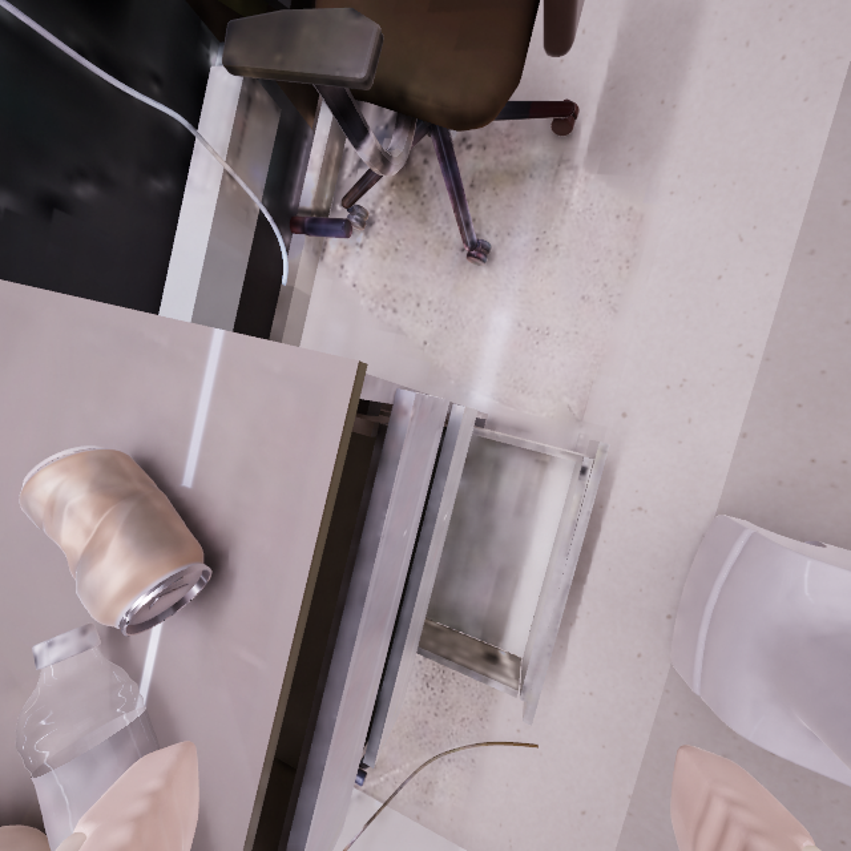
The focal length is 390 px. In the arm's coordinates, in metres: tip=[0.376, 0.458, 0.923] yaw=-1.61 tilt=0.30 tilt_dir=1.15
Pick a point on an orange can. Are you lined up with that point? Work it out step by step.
Orange can: at (119, 512)
Where the gripper would land: (526, 464)
Gap right in the image ≈ -0.222 m
Gap up in the image ≈ 0.030 m (measured in the arm's xy plane; from this camera angle, the point appears below the landing spot)
Image right, in the arm's axes = (cos(yaw), sin(yaw)) = (cos(-1.61), sin(-1.61)) = (-0.039, -0.999)
Image up, in the arm's axes = (-sin(yaw), cos(yaw)) = (0.999, -0.039)
Move = gap right * image right + gap up * image up = -0.222 * (-0.039, -0.999) + 0.030 * (0.999, -0.039) = (0.039, 0.221) m
Goal = tip + move = (0.376, 0.458) + (0.039, 0.221) = (0.415, 0.679) m
Length of the move = sqrt(0.039^2 + 0.221^2) = 0.224 m
Lined up (within 0.02 m)? 0.224 >= 0.02, so no
